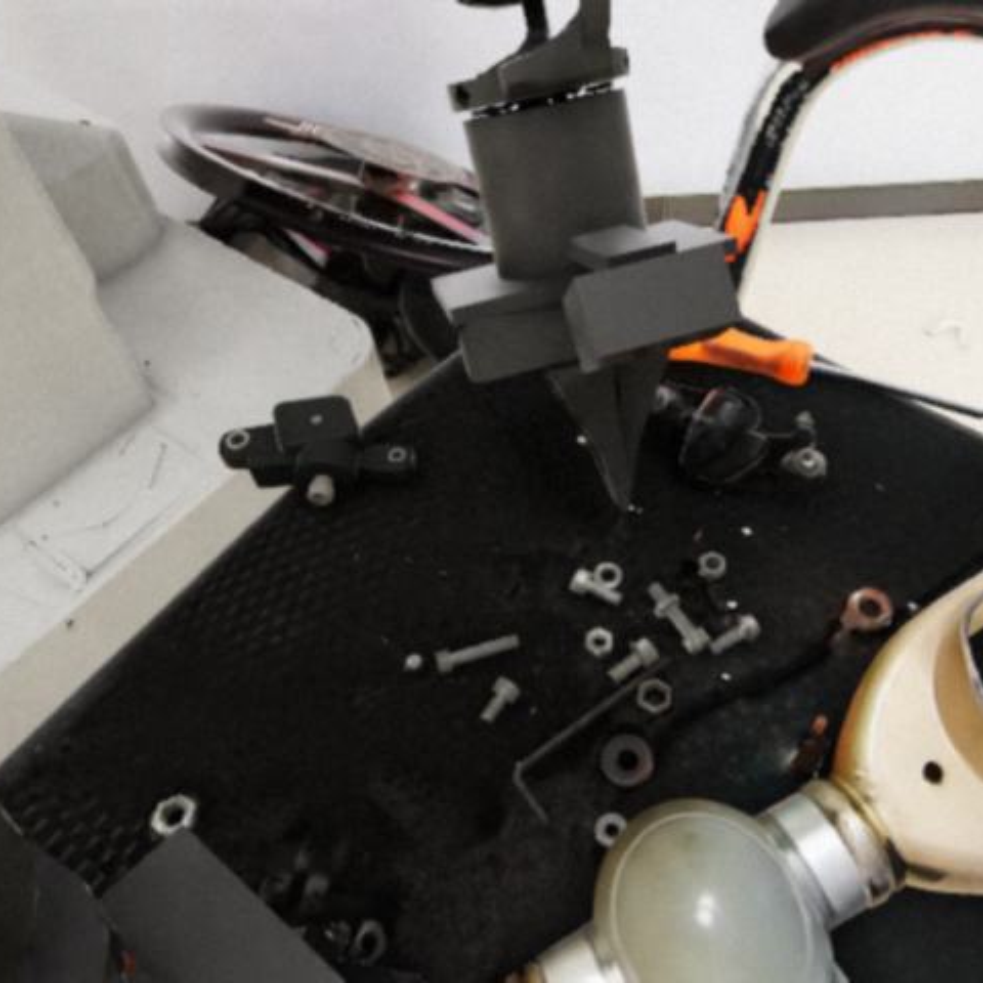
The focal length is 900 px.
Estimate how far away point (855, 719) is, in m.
0.301
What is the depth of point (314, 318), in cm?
79.5
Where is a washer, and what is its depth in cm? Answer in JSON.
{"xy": [615, 773], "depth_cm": 33.0}
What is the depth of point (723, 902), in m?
0.258
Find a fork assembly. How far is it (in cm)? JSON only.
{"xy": [969, 809], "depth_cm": 27.7}
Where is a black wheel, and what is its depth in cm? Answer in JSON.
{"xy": [398, 179], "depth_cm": 90.5}
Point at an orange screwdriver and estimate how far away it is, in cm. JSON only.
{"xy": [742, 355], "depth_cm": 44.5}
